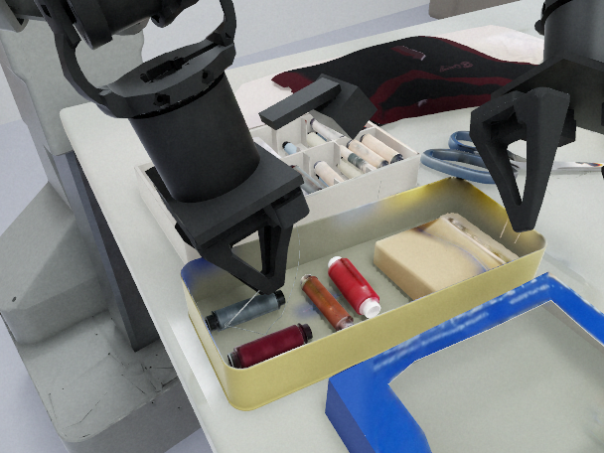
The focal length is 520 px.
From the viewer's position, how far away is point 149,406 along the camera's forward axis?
997 mm

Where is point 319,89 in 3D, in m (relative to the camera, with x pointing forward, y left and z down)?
(0.316, -0.010, -0.082)

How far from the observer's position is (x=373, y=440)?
11.31 inches

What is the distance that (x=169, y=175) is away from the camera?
0.281 metres

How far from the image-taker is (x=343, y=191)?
1.577 feet

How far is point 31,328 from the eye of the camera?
1.069 meters

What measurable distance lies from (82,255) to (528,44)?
921mm

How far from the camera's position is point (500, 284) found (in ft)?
1.289

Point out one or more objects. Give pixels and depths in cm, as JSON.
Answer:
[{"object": "large red thread spool", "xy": [354, 284], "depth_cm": 39.6}, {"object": "brown thread spool", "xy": [342, 322], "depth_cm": 37.8}]

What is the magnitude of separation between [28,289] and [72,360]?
168 millimetres

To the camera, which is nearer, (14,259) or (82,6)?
(82,6)

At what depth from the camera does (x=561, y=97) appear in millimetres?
290

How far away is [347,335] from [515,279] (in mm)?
148

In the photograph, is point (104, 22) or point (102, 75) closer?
point (104, 22)

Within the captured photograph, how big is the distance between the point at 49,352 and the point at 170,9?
1.025 meters

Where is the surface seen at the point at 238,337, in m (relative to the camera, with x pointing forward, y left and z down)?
(0.385, 0.046, 0.082)

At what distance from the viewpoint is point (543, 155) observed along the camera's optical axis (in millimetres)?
295

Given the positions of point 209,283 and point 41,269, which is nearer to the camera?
point 209,283
